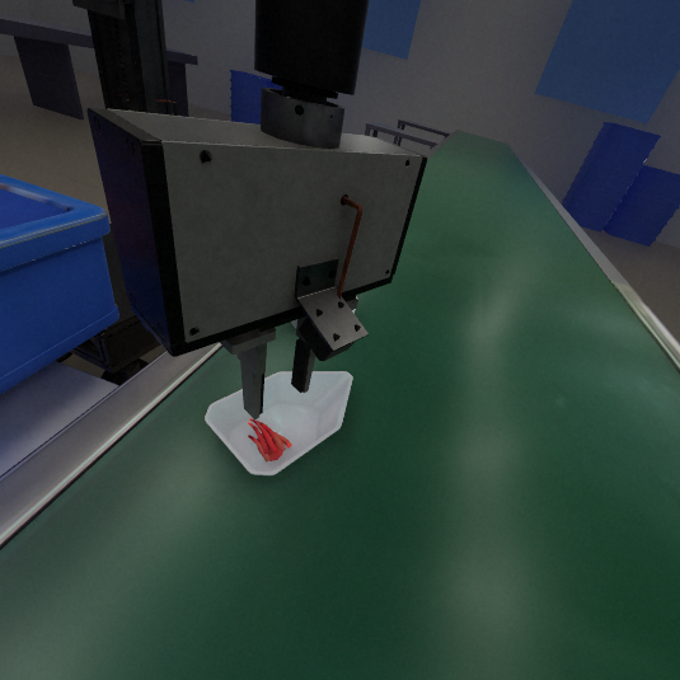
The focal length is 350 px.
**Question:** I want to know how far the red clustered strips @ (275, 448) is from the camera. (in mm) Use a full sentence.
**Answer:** The red clustered strips @ (275, 448) appear at a camera distance of 284 mm.

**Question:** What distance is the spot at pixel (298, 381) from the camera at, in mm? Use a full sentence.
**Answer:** From where the picture was taken, the spot at pixel (298, 381) is about 273 mm away.

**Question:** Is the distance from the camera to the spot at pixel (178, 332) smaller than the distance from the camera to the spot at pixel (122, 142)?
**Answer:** No.

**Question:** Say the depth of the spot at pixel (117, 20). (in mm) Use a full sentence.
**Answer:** The range from the camera to the spot at pixel (117, 20) is 933 mm.

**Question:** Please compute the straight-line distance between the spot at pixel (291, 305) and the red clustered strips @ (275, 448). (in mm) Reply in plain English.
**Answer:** Straight-line distance, the spot at pixel (291, 305) to the red clustered strips @ (275, 448): 143 mm.

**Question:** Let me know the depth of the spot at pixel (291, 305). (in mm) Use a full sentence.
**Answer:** From the lens, the spot at pixel (291, 305) is about 190 mm away.

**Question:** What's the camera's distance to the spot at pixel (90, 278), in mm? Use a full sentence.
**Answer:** The distance from the camera to the spot at pixel (90, 278) is 350 mm.

